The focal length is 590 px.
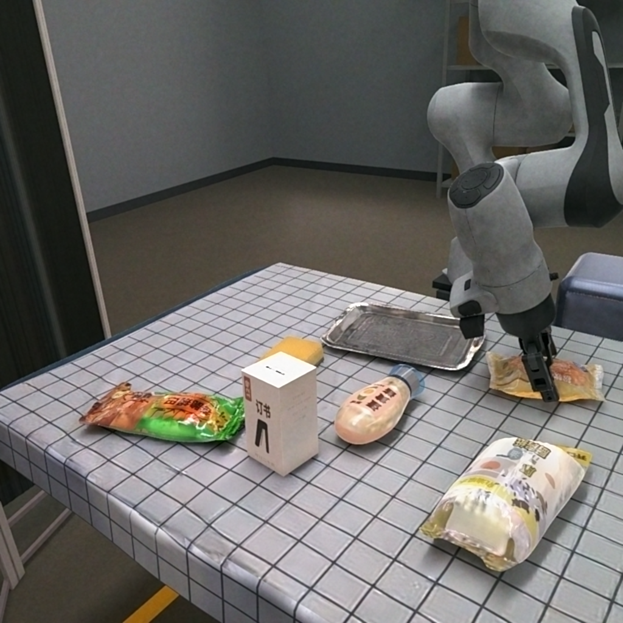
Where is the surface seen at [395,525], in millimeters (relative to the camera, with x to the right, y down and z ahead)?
(92, 235, 652)

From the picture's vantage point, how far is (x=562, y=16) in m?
0.693

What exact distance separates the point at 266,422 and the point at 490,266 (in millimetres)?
333

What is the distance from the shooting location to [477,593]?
570 mm

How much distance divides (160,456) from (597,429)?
0.578 metres

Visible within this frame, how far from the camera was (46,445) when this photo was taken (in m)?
0.808

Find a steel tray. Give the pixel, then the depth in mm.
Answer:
(364, 322), 1093 mm

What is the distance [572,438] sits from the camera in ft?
2.541

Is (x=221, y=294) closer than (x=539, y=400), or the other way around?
(x=539, y=400)

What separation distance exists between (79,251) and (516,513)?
1365 mm

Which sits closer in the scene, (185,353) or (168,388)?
(168,388)

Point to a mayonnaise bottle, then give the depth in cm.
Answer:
[370, 421], 75.4 cm

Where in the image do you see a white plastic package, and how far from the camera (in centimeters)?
(497, 522), 58.3 centimeters

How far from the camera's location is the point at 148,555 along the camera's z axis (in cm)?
68.8

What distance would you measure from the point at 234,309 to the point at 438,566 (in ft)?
2.271

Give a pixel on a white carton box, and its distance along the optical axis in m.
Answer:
[292, 396], 0.694 m

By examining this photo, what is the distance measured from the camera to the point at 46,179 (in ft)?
4.804

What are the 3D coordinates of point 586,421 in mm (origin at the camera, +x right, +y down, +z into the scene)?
(374, 149, 806)

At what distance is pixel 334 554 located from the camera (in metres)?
0.619

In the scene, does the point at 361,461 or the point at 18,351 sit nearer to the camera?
the point at 361,461

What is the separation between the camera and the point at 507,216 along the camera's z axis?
2.251 feet
